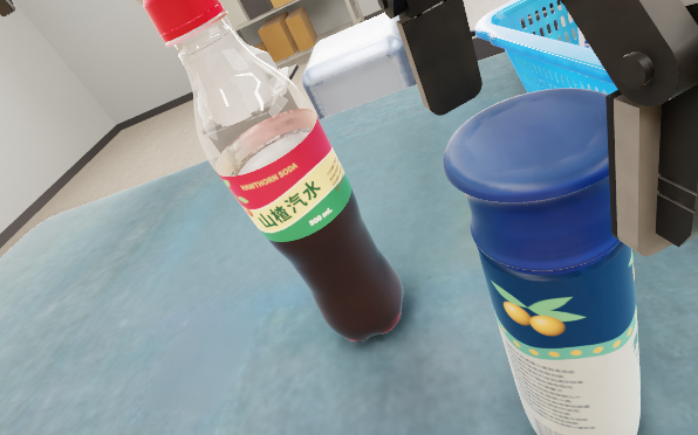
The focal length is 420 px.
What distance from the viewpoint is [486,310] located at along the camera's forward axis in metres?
0.282

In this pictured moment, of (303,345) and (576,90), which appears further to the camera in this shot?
(303,345)

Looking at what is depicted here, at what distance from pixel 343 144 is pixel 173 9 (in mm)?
385

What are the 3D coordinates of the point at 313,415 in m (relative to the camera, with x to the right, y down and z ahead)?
(-0.023, 0.131, 0.276)

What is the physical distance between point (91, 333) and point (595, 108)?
1.693ft

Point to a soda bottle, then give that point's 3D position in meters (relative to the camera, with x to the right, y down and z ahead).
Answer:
[360, 299], at (0.007, 0.054, 0.272)

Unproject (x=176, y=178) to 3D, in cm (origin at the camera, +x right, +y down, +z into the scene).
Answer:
(-29.6, -6.7, 71.9)

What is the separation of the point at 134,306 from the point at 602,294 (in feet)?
1.542

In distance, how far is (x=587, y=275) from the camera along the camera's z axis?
11.9 cm

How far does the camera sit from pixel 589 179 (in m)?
0.097

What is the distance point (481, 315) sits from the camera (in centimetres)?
28.1

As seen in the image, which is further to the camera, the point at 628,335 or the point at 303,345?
the point at 303,345

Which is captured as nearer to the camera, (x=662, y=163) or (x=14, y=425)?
(x=662, y=163)

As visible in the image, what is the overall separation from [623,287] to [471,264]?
0.189 m

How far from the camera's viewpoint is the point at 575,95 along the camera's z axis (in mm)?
121

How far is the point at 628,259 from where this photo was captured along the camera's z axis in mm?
126

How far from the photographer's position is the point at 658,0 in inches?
2.11

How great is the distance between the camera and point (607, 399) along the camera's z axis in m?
0.158
